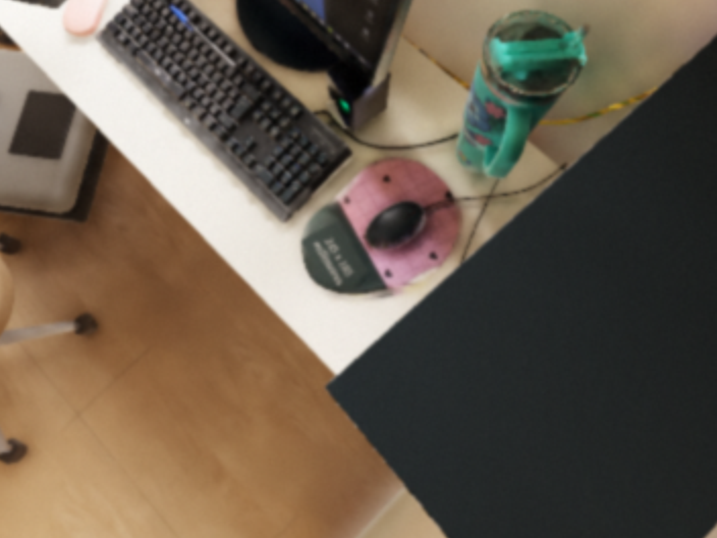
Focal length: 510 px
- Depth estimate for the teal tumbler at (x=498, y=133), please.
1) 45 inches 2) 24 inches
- 2
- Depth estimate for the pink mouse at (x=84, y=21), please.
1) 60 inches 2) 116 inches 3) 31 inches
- 3
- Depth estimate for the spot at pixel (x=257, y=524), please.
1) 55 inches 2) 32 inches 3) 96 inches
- 1
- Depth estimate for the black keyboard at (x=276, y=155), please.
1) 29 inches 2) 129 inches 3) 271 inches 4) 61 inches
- 1
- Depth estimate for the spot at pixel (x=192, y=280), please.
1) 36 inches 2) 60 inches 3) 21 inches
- 2
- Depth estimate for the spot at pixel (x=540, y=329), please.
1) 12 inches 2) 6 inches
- 1
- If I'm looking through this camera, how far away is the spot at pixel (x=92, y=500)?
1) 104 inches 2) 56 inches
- 2
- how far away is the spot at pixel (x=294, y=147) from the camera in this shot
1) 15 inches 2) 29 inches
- 2
